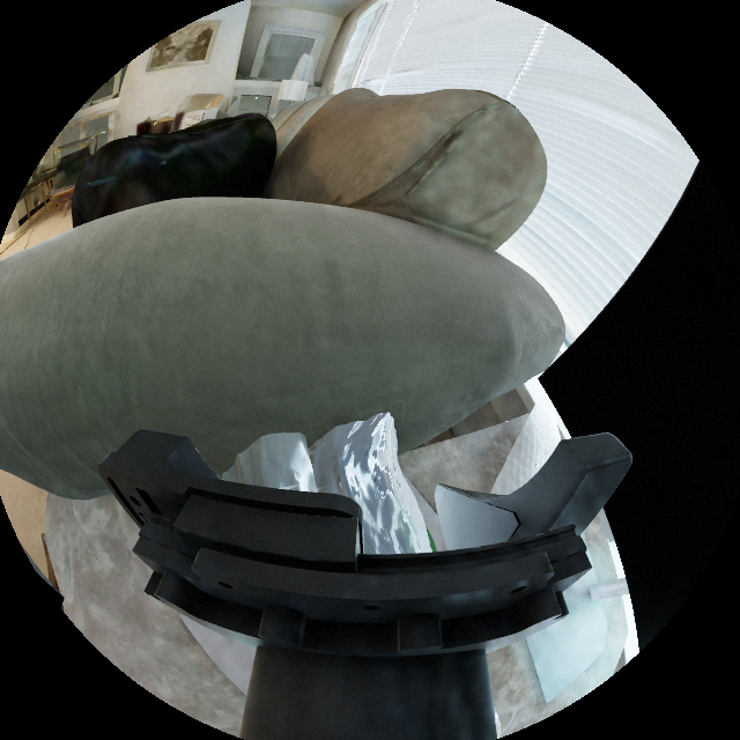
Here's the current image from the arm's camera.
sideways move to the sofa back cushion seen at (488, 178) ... 10.9 cm right
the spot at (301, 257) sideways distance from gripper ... 4.4 cm left
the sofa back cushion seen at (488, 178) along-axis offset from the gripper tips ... 15.3 cm
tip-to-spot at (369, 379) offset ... 0.3 cm left / 6.0 cm up / 2.8 cm forward
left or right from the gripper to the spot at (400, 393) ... Right
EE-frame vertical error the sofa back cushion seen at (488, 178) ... 21.4 cm up
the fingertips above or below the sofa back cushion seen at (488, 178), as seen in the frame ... Below
